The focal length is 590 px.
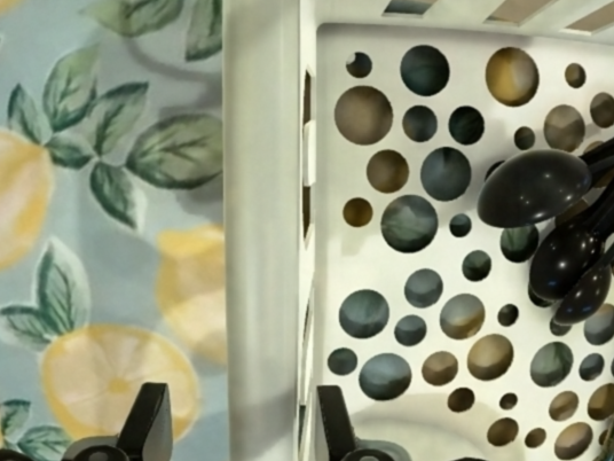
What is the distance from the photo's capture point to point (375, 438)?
0.843 ft

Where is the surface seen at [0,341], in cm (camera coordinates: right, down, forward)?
(-15.4, 5.6, 26.6)

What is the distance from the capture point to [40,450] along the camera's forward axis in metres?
0.28

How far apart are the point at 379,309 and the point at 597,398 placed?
14.0 centimetres

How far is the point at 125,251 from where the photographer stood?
10.32 inches

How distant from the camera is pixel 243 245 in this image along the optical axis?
14.8 cm

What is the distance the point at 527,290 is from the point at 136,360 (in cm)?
18.9

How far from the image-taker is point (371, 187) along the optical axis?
25.1 centimetres

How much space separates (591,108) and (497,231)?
0.08 m

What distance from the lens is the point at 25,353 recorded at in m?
0.27

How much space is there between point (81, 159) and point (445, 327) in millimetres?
188

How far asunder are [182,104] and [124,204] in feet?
0.17

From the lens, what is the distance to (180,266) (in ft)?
0.87

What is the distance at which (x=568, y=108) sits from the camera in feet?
0.86

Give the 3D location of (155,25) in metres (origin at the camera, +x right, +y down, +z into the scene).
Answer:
(-0.066, -0.091, 0.244)

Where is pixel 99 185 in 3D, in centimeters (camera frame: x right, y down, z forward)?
(-9.4, -2.1, 25.6)

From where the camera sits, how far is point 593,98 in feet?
0.86

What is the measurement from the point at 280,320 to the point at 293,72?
63 millimetres
